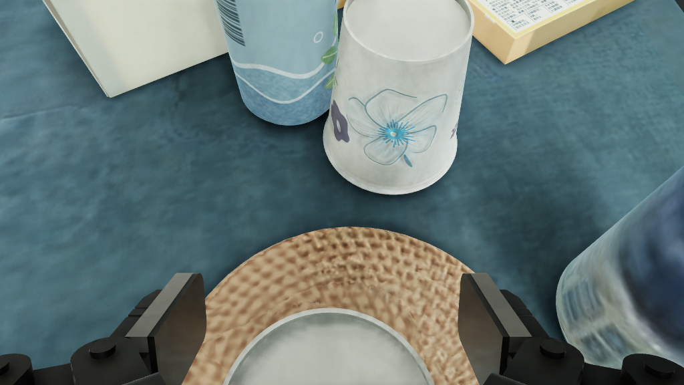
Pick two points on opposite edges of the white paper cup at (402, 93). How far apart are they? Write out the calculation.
Real size ≈ 5.8 cm
Edges: (333, 84), (461, 102)
Apparent size = √((461 − 333)² + (102 − 84)²) = 129 px
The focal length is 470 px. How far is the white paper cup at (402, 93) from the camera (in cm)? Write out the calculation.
Distance = focal length × real size ÷ apparent size = 470 × 5.8 ÷ 129 = 21.1 cm
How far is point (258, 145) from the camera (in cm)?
25.9
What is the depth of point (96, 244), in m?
0.229
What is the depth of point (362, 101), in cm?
20.2
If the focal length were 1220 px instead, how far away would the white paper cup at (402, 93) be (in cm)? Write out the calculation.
Distance = focal length × real size ÷ apparent size = 1220 × 5.8 ÷ 129 = 54.9 cm
